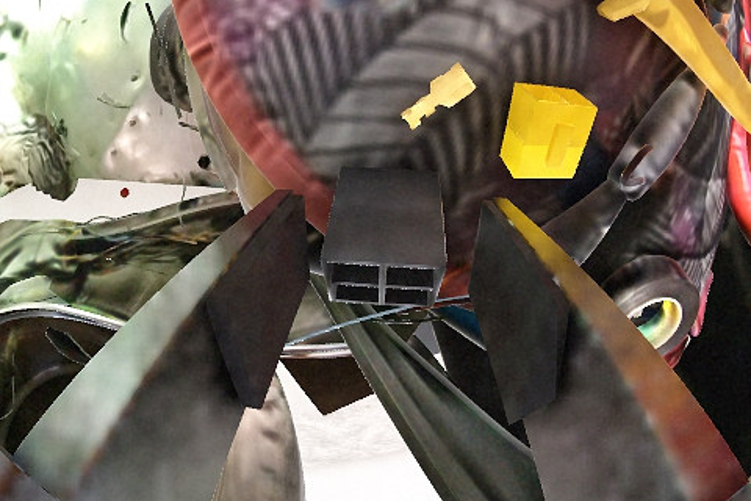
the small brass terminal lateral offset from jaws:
1.4 centimeters right
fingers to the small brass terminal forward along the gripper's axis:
1.2 centimeters
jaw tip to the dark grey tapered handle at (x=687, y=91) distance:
11.0 centimeters
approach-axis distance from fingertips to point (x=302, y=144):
2.2 centimeters
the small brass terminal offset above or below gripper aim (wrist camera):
3.5 centimeters up
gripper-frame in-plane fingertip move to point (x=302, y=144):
2.5 centimeters left, 1.9 centimeters up
